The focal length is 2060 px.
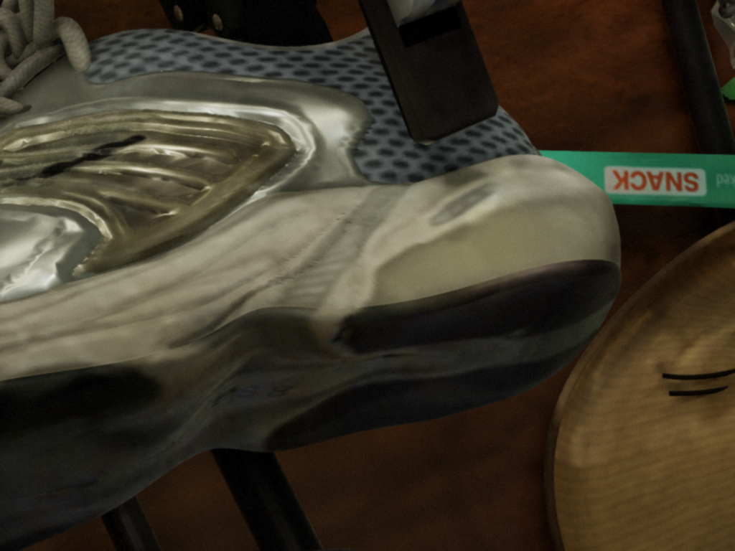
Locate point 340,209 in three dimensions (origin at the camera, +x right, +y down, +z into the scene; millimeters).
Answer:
(-6, -15, 465)

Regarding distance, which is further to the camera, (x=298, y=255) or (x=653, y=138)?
(x=653, y=138)

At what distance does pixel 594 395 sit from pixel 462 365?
402 millimetres

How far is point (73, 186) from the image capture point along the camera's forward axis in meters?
0.45

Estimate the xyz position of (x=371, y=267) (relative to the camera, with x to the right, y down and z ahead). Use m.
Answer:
(0.001, -0.002, 0.455)

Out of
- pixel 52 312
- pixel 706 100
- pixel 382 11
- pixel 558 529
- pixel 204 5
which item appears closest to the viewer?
pixel 52 312

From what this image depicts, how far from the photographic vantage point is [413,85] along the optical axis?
45.6cm

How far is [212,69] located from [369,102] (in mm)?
38

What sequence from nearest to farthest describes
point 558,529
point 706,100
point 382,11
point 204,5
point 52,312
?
1. point 52,312
2. point 382,11
3. point 204,5
4. point 558,529
5. point 706,100

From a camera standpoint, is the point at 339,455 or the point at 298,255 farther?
the point at 339,455

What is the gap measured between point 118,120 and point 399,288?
0.08m

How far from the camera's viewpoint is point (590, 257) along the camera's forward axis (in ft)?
1.57

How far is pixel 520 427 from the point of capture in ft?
2.96

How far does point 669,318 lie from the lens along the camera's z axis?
2.979 ft

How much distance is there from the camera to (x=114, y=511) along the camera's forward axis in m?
0.69

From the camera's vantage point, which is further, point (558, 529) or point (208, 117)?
point (558, 529)

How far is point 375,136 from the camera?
47.9 cm

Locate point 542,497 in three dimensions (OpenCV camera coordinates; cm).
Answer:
(7.5, 9.5, 88.5)

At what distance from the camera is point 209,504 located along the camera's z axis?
0.86 m

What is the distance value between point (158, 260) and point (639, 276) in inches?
20.95

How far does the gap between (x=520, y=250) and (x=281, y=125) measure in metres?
0.06

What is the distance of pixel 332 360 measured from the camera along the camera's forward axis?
1.561 ft

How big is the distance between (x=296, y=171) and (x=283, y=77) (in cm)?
2.8
